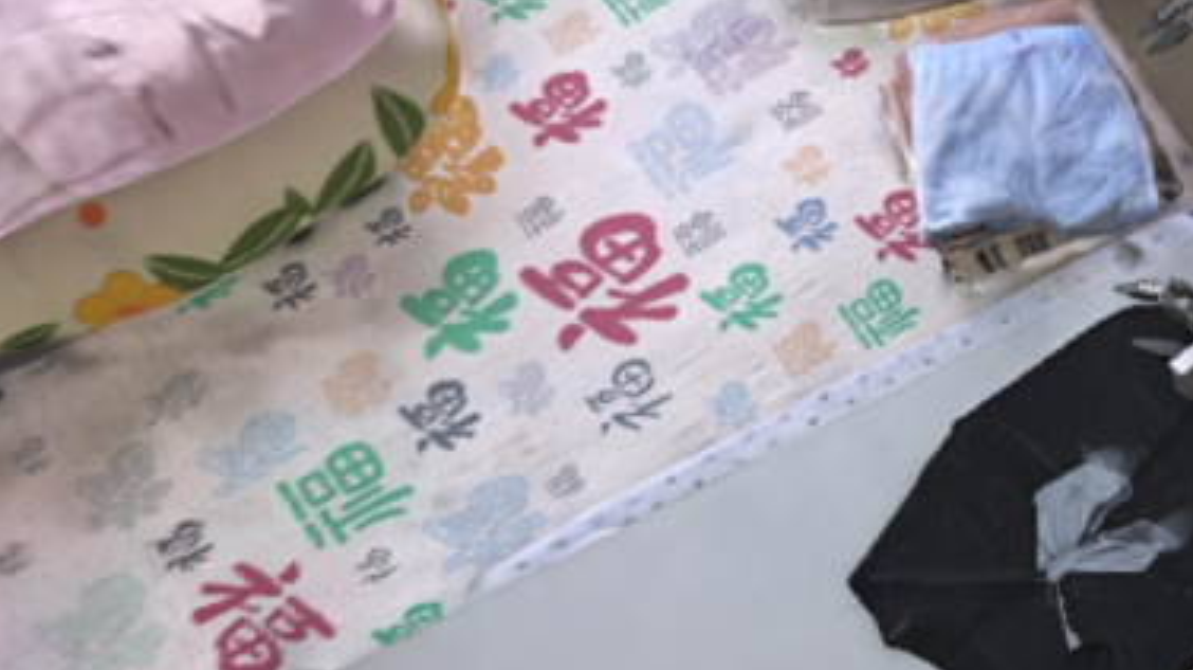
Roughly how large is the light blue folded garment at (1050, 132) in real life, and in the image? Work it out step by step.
True span ≈ 29.8 cm
Endpoints: (914, 144), (1142, 125)
Span in the image = √((1142 − 914)² + (144 − 125)²) = 229 px
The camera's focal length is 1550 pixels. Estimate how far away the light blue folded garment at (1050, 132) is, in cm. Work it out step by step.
Distance = focal length × true span ÷ span in the image = 1550 × 29.8 ÷ 229 = 201.7 cm
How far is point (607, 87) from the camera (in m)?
2.203
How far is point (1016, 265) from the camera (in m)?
2.049
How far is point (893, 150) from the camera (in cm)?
211.1
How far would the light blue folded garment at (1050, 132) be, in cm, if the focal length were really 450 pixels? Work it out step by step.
Distance = focal length × true span ÷ span in the image = 450 × 29.8 ÷ 229 = 58.6 cm
